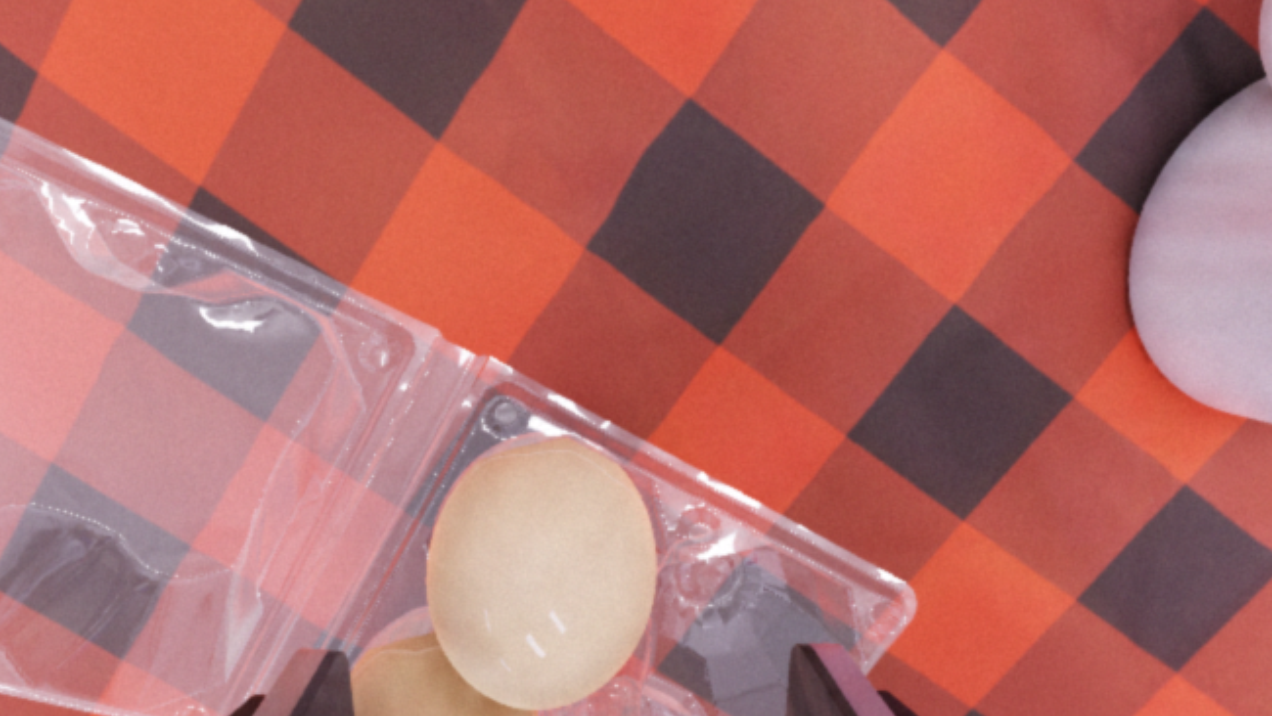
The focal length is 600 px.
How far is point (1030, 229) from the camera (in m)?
0.142
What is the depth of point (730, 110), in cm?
13.6
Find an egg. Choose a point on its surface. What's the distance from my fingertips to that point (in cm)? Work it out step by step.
Where the fingertips would meet: at (571, 657), depth: about 10.3 cm
Egg: at (541, 638), depth: about 8.9 cm
Forward = object depth - fingertip depth = 8.9 - 10.3 = -1.4 cm
Right of the fingertips: about -0.5 cm
Down from the fingertips: about -1.0 cm
Distance = sqrt(forward^2 + right^2 + down^2) = sqrt((-1.4)^2 + (-0.5)^2 + (-1.0)^2) = 1.8 cm
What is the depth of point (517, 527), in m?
0.097
